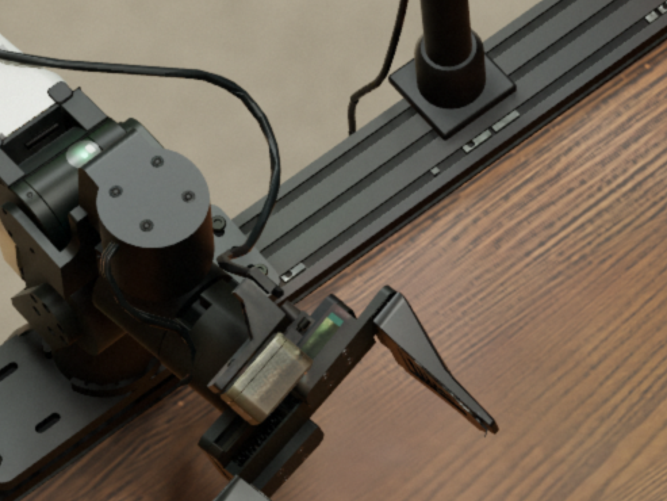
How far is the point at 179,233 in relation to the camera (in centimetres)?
216.5

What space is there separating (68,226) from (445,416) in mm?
297

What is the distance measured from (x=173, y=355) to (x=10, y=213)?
0.12 meters

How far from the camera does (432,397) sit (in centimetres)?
245.8

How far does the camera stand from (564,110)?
2539mm

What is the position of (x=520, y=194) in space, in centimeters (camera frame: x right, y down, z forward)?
(10.7, -3.2, 251.7)

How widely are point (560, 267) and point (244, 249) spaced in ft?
0.99

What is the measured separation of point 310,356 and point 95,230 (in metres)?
0.14

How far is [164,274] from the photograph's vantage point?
2187 millimetres

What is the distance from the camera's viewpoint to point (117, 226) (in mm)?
2167

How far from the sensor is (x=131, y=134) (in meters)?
2.19

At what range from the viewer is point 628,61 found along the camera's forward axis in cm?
255.2

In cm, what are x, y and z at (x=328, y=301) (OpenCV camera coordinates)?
(-0.3, 2.5, 220.7)

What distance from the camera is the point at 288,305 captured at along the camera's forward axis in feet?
7.07

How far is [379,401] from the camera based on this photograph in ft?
8.07

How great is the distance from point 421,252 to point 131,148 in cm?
35.1

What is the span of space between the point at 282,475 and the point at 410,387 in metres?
0.24

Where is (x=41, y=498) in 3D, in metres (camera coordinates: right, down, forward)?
(-0.162, 0.138, 2.441)
